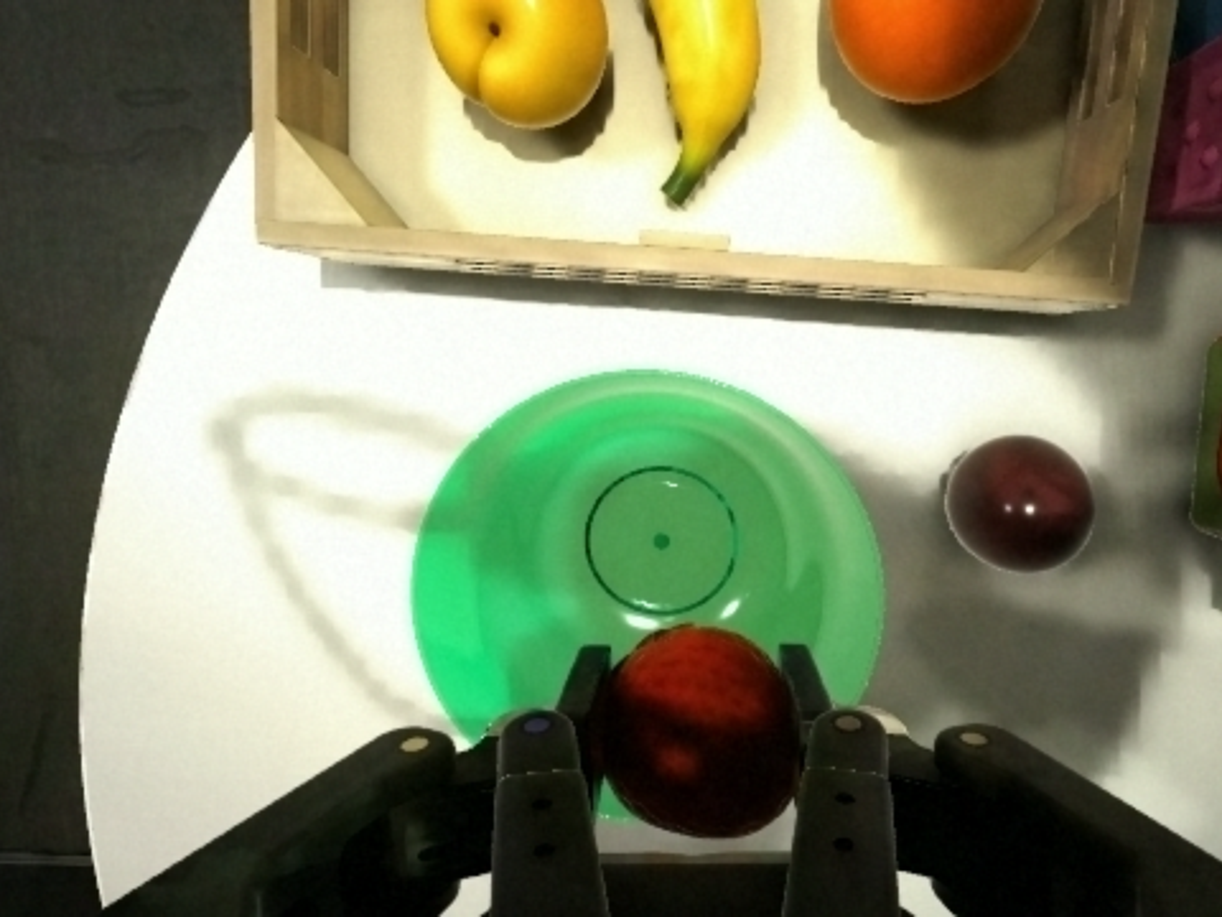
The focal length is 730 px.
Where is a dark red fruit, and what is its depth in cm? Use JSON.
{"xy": [709, 778], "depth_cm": 13.5}
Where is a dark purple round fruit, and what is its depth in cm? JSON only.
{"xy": [1006, 513], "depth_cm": 26.2}
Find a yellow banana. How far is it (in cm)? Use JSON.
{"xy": [703, 67], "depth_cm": 25.0}
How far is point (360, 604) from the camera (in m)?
0.325
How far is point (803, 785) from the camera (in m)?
0.096
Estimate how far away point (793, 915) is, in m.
0.073
